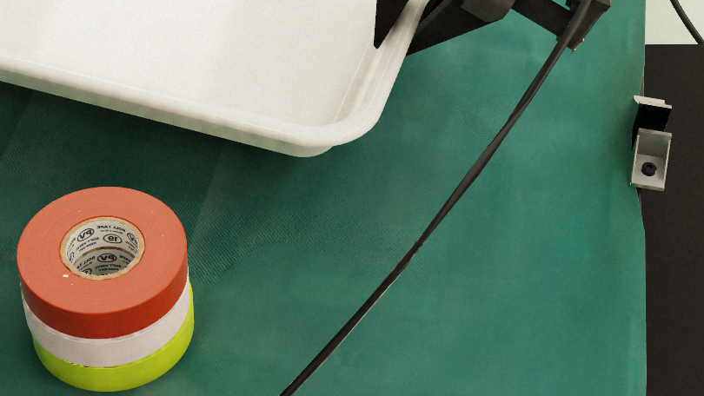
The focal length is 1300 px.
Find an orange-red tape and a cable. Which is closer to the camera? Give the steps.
Orange-red tape: at (106, 313), depth: about 56.7 cm
Cable: at (674, 1), depth: about 94.1 cm
Depths: 56.7 < 94.1
Answer: orange-red tape
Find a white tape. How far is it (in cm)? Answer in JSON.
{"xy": [89, 357], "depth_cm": 58.7}
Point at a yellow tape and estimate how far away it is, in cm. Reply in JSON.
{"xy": [137, 378], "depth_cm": 60.5}
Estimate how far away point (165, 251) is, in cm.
59.4
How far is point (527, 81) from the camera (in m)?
0.790
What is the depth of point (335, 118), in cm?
69.1
